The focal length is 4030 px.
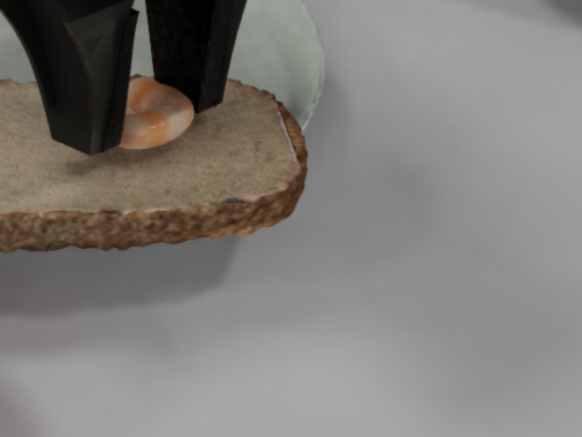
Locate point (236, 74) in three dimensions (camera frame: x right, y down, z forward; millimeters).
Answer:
(-20, -54, 1513)

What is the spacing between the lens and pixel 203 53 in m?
1.414

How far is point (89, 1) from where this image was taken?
134.6 centimetres

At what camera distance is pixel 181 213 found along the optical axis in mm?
1390

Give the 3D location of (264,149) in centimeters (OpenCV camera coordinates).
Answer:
(-0.9, -2.4, 142.4)

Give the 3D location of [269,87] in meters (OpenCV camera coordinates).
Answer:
(-0.008, -0.049, 1.509)

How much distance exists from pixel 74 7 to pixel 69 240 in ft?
0.295

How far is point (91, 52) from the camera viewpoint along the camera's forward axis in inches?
53.50

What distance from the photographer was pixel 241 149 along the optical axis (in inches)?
56.06

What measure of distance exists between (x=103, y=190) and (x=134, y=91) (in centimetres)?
4.7

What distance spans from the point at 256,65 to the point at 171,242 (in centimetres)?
14.3

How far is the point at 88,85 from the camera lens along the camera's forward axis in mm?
1371

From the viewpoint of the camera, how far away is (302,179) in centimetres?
141.3

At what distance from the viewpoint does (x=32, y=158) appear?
140.8 cm

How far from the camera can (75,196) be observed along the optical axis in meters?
1.391

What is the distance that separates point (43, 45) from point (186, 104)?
0.199ft

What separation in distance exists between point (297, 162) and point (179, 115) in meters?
0.045
